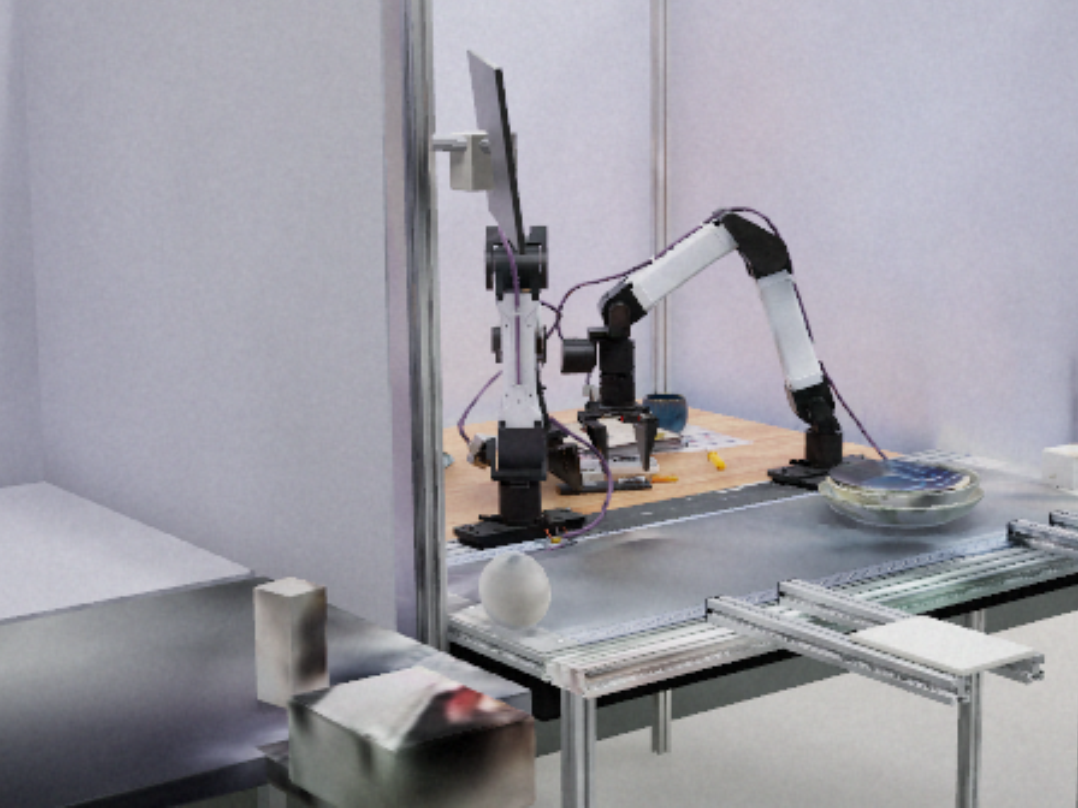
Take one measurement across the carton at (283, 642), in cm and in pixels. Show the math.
Physical size ~ 7.9 cm
Opposite edges: (255, 644), (327, 641)
Size in pixels = sqrt((327 - 255)**2 + (644 - 641)**2) = 72 px
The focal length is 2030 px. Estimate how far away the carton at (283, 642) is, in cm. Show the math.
Distance from the camera = focal length * physical size / size in pixels = 2030 * 7.9 / 72 = 222.7 cm
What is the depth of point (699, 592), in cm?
264.3
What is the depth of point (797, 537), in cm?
292.2
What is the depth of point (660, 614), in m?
2.549
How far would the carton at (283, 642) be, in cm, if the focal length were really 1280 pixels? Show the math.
Distance from the camera = focal length * physical size / size in pixels = 1280 * 7.9 / 72 = 140.4 cm
